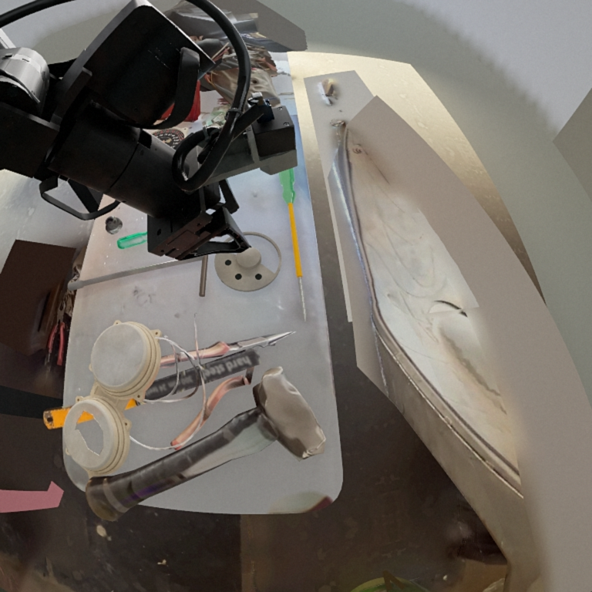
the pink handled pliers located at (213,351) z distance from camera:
340 millimetres
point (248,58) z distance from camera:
181 millimetres
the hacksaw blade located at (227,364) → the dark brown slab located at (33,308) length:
852 millimetres
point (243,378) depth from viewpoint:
324 millimetres
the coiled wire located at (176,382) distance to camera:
318 millimetres
